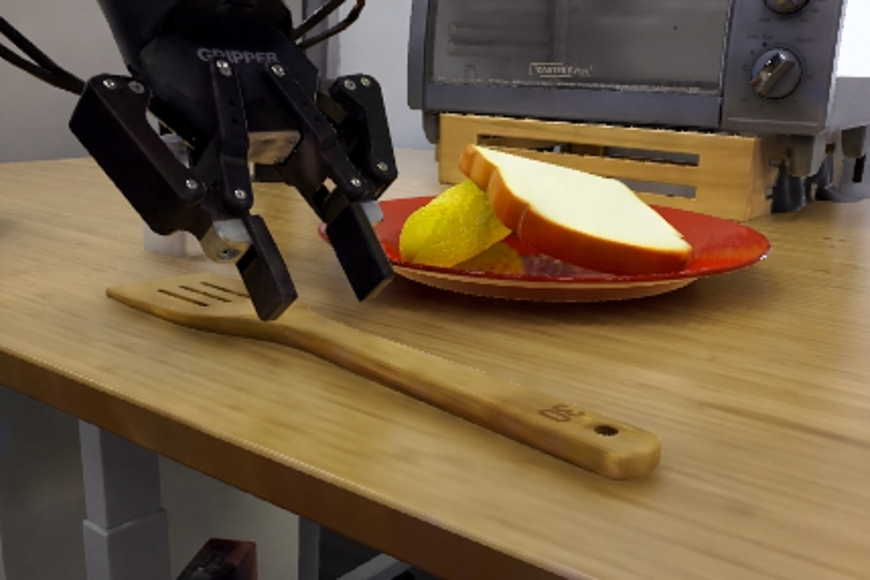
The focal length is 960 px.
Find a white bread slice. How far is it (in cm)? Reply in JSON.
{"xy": [587, 238], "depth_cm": 48.2}
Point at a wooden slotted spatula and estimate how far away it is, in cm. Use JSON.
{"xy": [570, 424], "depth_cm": 30.1}
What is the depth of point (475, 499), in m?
0.27
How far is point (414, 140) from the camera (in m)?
1.27
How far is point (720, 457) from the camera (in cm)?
30.5
